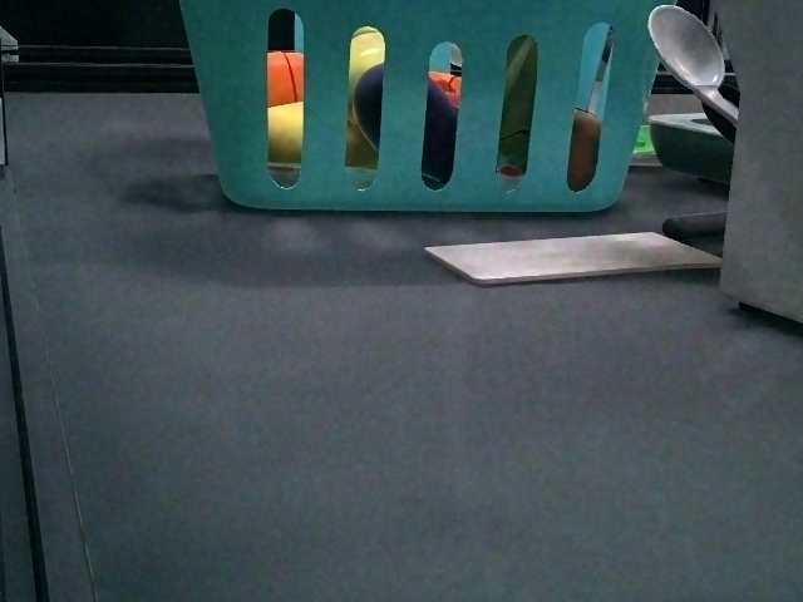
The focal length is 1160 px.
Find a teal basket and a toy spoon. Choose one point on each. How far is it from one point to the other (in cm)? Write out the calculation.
Teal basket: pixel (569, 68), depth ≈ 48.7 cm
Toy spoon: pixel (698, 67), depth ≈ 40.4 cm
Gap in the image plane ≈ 4.2 cm
Depth gap = 48.7 - 40.4 = 8.3 cm
Distance = √(gap in the image plane² + depth gap²) = √(4.2² + 8.3²) = 9.3 cm
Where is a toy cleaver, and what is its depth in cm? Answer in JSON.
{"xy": [533, 267], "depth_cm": 41.9}
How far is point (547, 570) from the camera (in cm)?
21.5
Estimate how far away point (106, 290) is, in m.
0.38
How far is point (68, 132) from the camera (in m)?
0.69
